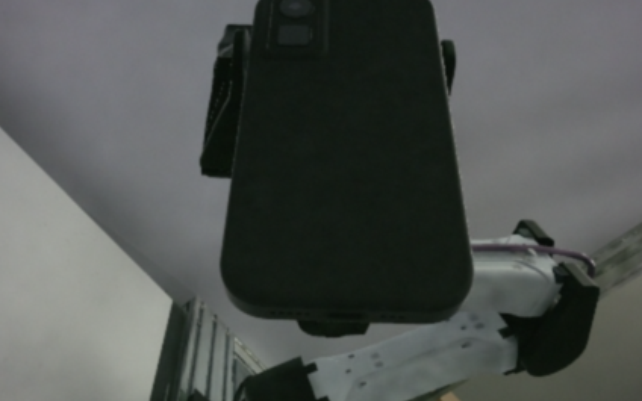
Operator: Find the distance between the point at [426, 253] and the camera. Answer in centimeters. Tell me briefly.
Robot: Somewhere near 17.0 cm.
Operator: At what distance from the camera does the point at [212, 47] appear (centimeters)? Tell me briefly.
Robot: Around 71.4 cm.
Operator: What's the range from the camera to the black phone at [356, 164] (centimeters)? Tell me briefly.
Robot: That's 19.0 cm.
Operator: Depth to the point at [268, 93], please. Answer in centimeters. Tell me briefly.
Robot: 20.9 cm or so.
